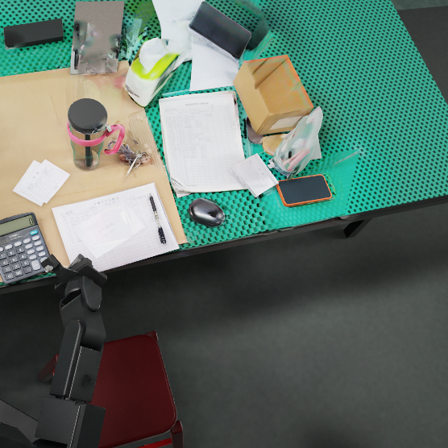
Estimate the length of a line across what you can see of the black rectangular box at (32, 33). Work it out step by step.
Real size ≈ 16.5 cm
Edge pixels: (4, 38), (62, 29)
Size in the image = √((62 - 4)² + (38 - 29)²) = 59 px
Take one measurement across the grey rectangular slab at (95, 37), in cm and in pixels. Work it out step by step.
Real size ≈ 13.7 cm
Edge pixels: (72, 36), (120, 40)
Size in the image = √((120 - 72)² + (40 - 36)²) = 48 px
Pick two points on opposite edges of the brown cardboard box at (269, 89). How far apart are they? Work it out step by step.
Real size ≈ 22.3 cm
Edge pixels: (254, 59), (290, 130)
Size in the image = √((290 - 254)² + (130 - 59)²) = 80 px
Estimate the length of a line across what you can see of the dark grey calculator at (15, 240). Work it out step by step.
Real size ≈ 15.1 cm
Edge pixels: (7, 217), (29, 277)
Size in the image = √((29 - 7)² + (277 - 217)²) = 64 px
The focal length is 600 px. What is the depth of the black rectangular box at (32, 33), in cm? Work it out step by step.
Distance = focal length · real size / size in the image = 600 · 16.5 / 59 = 167.8 cm
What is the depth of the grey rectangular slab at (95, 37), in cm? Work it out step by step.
Distance = focal length · real size / size in the image = 600 · 13.7 / 48 = 171.2 cm
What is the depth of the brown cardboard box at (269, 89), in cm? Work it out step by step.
Distance = focal length · real size / size in the image = 600 · 22.3 / 80 = 167.2 cm
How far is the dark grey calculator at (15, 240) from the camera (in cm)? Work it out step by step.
Distance = focal length · real size / size in the image = 600 · 15.1 / 64 = 141.6 cm
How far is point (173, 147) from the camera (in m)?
1.629
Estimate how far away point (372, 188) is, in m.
1.708
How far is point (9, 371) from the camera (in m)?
2.037
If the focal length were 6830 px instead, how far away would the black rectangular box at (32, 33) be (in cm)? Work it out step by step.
Distance = focal length · real size / size in the image = 6830 · 16.5 / 59 = 1910.1 cm
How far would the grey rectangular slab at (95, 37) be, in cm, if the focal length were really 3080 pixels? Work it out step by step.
Distance = focal length · real size / size in the image = 3080 · 13.7 / 48 = 879.1 cm
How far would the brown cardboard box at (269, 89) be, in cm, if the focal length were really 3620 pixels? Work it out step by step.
Distance = focal length · real size / size in the image = 3620 · 22.3 / 80 = 1009.1 cm
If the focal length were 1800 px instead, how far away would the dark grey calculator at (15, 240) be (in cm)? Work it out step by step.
Distance = focal length · real size / size in the image = 1800 · 15.1 / 64 = 424.7 cm
